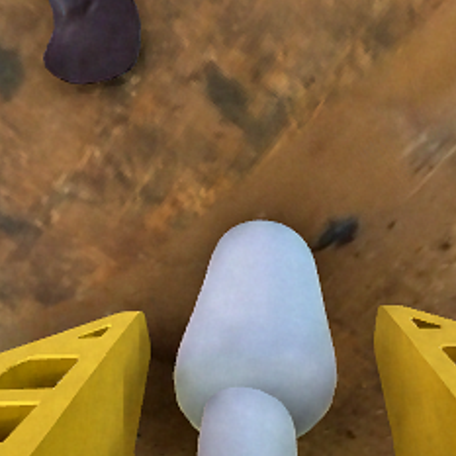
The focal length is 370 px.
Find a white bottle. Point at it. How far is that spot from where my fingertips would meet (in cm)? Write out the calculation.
Where the fingertips would meet: pixel (262, 322), depth ≈ 8.9 cm
White bottle: pixel (257, 337), depth ≈ 6.6 cm
Ahead = object depth - fingertip depth = 6.6 - 8.9 = -2.3 cm
Right of the fingertips ≈ -0.1 cm
Down from the fingertips ≈ -0.5 cm
Distance = √(ahead² + right² + down²) = √((-2.3)² + (-0.1)² + (-0.5)²) = 2.4 cm
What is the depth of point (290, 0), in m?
0.085
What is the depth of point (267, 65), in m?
0.089
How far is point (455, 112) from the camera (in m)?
0.093
